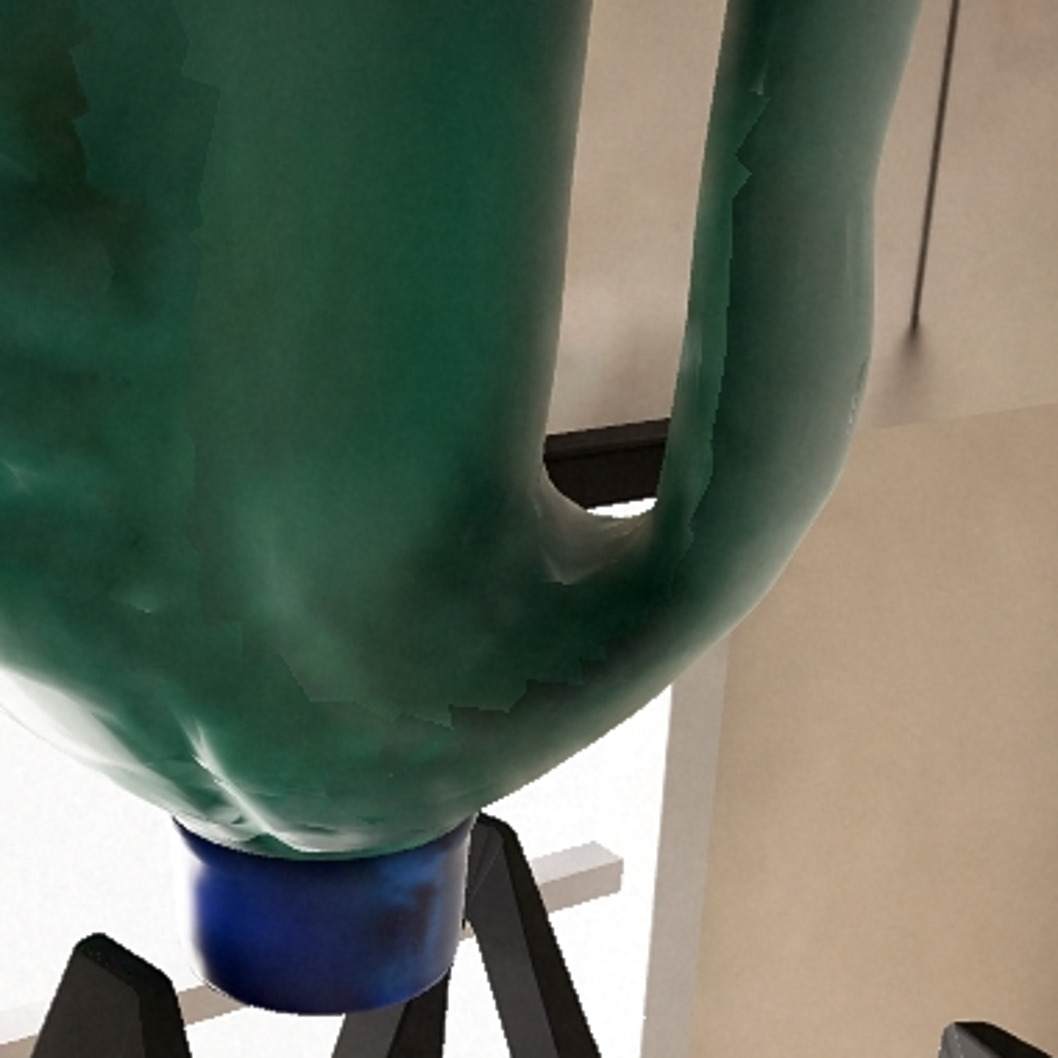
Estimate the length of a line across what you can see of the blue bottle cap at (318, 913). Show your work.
Real span ≈ 3.1 cm
Edges: (175, 912), (461, 915)
Apparent span = √((461 - 175)² + (915 - 912)²) = 286 px
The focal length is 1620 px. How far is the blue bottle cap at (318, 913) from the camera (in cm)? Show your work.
Distance from the camera = focal length × real span / apparent span = 1620 × 3.1 / 286 = 17.6 cm
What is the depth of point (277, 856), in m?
0.163
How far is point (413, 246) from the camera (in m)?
0.127
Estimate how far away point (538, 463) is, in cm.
16.5
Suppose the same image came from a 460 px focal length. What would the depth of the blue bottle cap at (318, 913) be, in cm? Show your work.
Distance from the camera = focal length × real span / apparent span = 460 × 3.1 / 286 = 5.0 cm
